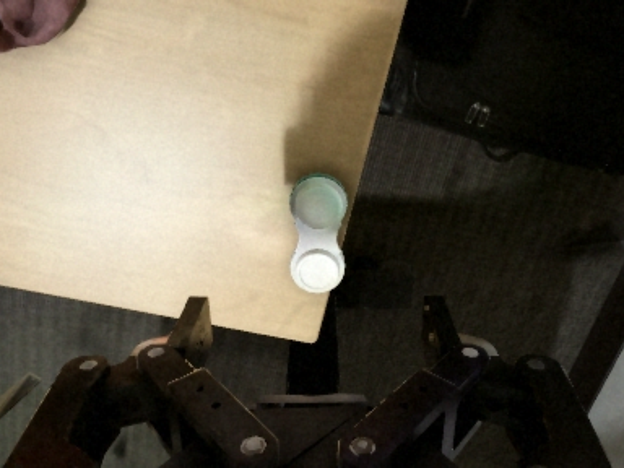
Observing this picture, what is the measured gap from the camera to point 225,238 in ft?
0.96

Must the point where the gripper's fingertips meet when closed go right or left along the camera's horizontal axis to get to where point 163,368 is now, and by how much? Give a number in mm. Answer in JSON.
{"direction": "left", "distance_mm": 47}

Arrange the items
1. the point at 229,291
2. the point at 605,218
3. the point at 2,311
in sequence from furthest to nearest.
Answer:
the point at 2,311 > the point at 605,218 > the point at 229,291

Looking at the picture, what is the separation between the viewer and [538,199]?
1.08 m

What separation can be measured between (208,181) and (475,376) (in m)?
0.18

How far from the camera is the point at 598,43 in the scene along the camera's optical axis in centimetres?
73.5

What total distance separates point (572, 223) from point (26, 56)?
1.11 meters

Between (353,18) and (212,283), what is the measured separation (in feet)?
0.54

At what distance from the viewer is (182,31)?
252 mm

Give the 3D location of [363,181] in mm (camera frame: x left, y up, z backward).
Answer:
(-108, 111, -1075)

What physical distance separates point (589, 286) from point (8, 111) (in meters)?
1.21

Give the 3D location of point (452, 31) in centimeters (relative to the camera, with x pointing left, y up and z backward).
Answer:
(-20.2, 29.1, -72.8)

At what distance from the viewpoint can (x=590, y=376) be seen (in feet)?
3.89

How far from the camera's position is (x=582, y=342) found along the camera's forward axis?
48.07 inches

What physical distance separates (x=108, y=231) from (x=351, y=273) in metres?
0.80

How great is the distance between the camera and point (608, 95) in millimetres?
766

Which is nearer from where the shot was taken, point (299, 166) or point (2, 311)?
point (299, 166)

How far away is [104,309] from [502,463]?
1.11 m

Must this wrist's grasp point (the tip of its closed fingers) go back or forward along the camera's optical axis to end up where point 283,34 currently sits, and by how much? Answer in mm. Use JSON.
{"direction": "forward", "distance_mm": 31}

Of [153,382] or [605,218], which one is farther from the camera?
[605,218]

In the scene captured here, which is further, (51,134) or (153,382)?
(51,134)

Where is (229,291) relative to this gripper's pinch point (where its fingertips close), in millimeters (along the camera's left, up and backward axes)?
(51, -6, -87)

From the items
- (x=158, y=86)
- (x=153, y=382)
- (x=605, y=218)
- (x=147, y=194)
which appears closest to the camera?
(x=153, y=382)

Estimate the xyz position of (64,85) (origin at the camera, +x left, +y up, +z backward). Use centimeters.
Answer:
(12.5, 7.5, -26.2)

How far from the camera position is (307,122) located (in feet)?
0.88

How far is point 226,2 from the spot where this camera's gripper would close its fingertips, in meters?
0.15

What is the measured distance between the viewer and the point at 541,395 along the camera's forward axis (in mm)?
140
